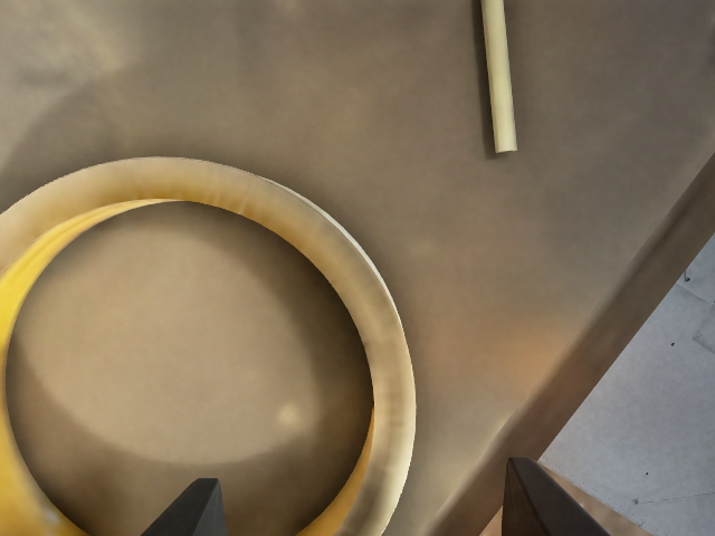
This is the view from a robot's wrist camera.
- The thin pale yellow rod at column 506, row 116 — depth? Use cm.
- 16.1 centimetres
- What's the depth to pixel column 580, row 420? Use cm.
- 72.6 centimetres
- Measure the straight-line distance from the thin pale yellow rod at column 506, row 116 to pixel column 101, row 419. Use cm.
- 9.8 centimetres
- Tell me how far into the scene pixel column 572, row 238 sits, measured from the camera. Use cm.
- 16.8 centimetres
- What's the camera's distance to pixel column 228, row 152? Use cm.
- 16.8 centimetres
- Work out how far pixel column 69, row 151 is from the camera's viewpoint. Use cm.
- 16.8 centimetres
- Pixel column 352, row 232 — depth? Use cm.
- 16.8 centimetres
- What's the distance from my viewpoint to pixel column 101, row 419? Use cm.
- 17.2 centimetres
